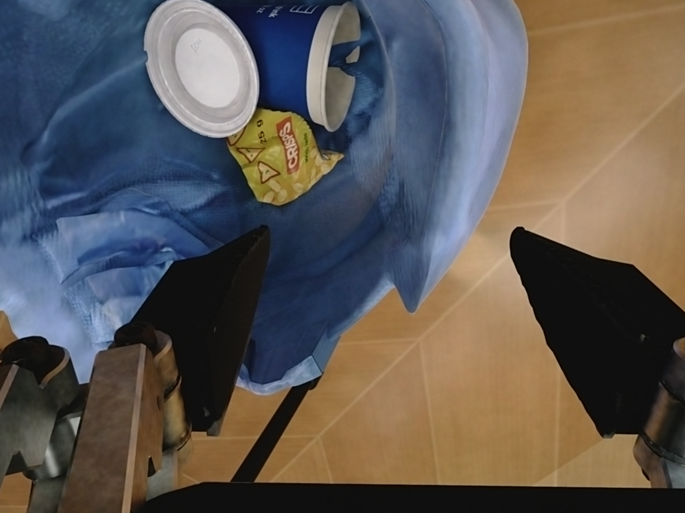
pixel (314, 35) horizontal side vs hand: left
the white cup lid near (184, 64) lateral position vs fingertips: left by 5.1 inches
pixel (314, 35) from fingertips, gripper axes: left by 1.4 inches, up by 1.9 inches and forward by 8.2 inches
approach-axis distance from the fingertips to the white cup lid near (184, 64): 9.0 inches
